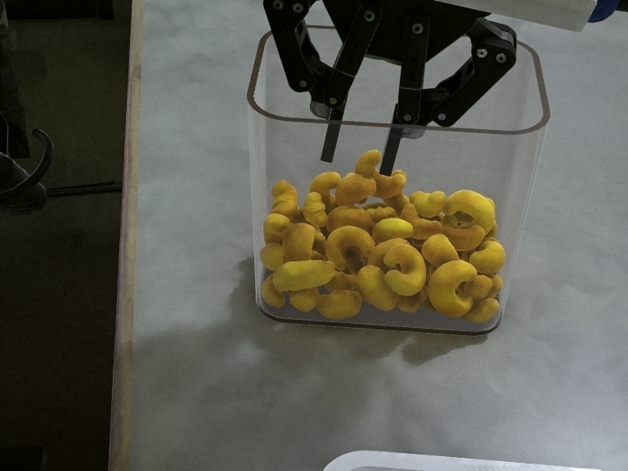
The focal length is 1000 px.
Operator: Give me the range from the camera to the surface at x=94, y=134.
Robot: Its depth is about 2.09 meters.
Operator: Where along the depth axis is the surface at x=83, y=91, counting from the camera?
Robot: Roughly 2.21 meters.
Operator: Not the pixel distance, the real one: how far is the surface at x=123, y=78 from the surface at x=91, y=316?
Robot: Around 0.77 meters.
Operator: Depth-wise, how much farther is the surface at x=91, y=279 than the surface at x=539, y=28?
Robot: The surface at x=91, y=279 is 0.84 meters farther back.
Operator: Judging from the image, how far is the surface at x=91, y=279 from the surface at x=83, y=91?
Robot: Looks like 0.62 meters.
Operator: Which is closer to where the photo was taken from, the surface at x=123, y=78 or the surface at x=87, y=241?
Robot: The surface at x=87, y=241, I think.
